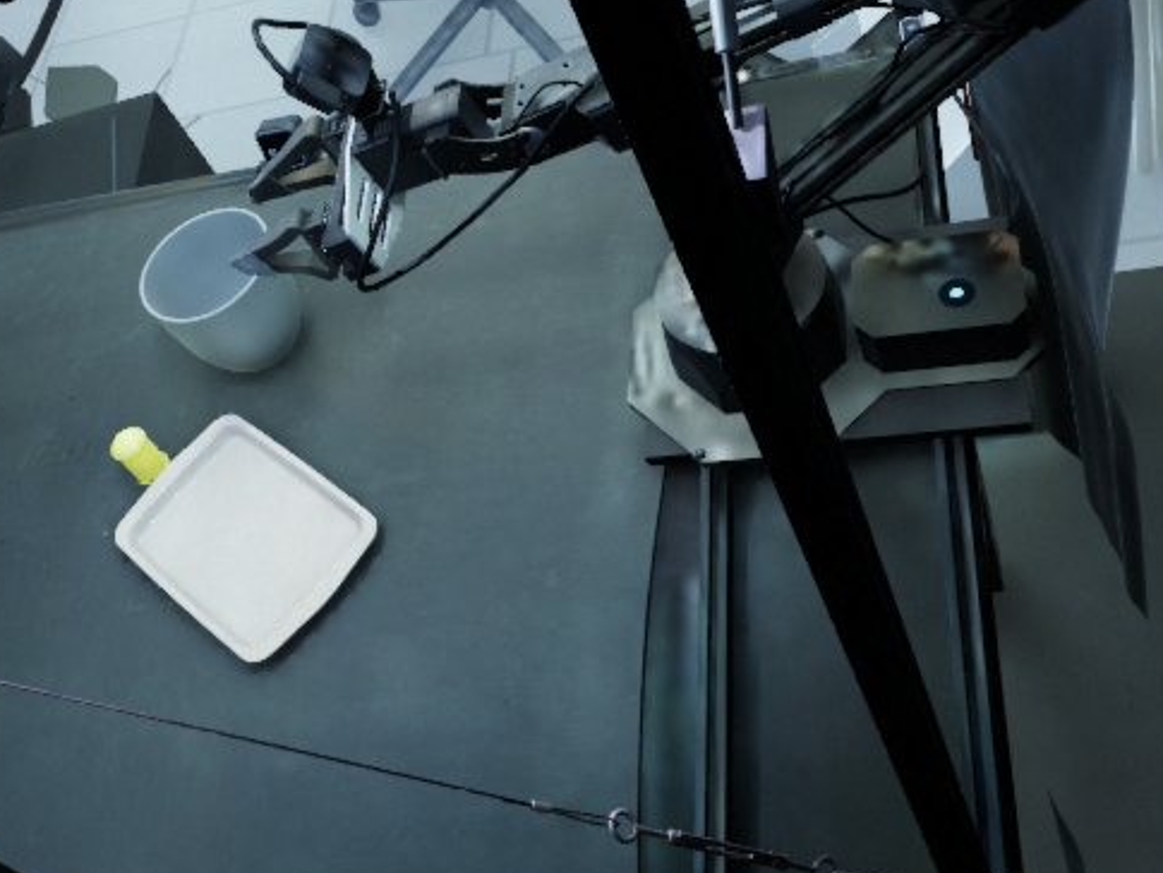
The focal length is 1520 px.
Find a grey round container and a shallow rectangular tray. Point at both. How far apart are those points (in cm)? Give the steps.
Grey round container: at (262, 329), depth ≈ 129.9 cm
Shallow rectangular tray: at (272, 555), depth ≈ 122.3 cm
Difference in the image plane ≈ 18.0 cm
Depth difference = 129.9 - 122.3 = 7.6 cm
Total distance = sqrt(difference in the image plane^2 + depth difference^2) = sqrt(18.0^2 + 7.6^2) = 19.5 cm
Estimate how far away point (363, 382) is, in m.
1.306
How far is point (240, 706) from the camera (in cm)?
115.0
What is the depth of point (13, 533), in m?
1.348
